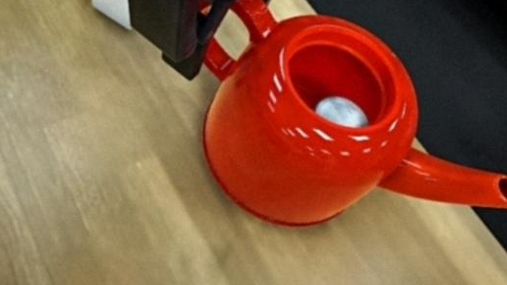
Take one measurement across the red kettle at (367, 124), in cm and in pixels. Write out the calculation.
Physical span ≈ 9.4 cm
Endpoints: (337, 215), (392, 51)
Span in the image = √((392 − 337)² + (215 − 51)²) = 173 px
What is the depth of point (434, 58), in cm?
139.6
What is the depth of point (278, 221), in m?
0.25
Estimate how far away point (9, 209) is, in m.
0.23
